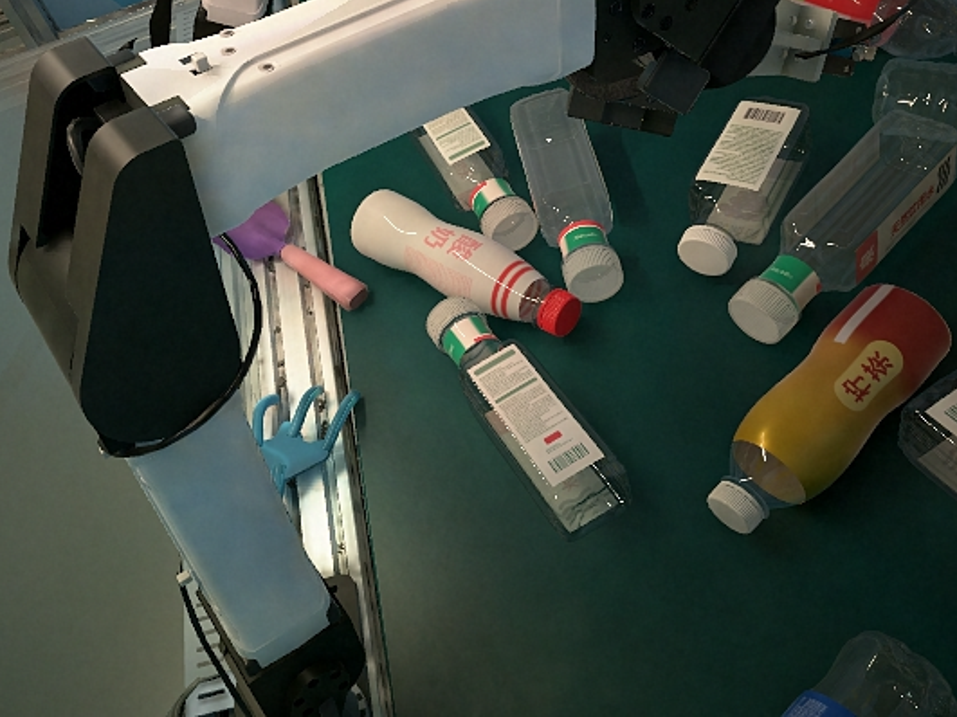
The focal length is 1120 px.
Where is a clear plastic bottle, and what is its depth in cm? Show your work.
Position in the image: (849, 208)
Edge pixels: (825, 176), (895, 244)
Span in the image = √((895 - 825)² + (244 - 176)²) = 98 px
Actual span ≈ 6.7 cm
Depth = focal length · actual span / span in the image = 1120 · 6.7 / 98 = 76.6 cm
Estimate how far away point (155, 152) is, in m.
0.360
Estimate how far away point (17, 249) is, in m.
0.447
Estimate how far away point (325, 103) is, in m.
0.408
